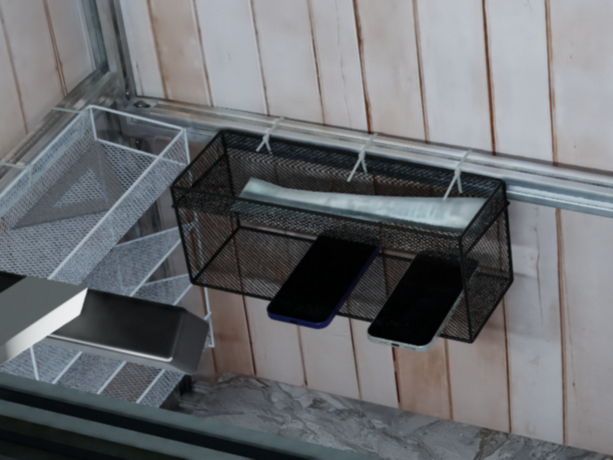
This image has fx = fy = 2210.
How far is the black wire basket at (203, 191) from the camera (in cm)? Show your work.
Physical size ≈ 35.9 cm
Edges: (172, 201), (513, 266)
Size in pixels = √((513 - 172)² + (266 - 201)²) = 347 px
Distance from the camera = focal length · physical size / size in pixels = 2210 · 35.9 / 347 = 228.6 cm
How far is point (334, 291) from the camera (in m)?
2.30
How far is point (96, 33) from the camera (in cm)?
236.5
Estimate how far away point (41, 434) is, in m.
1.10
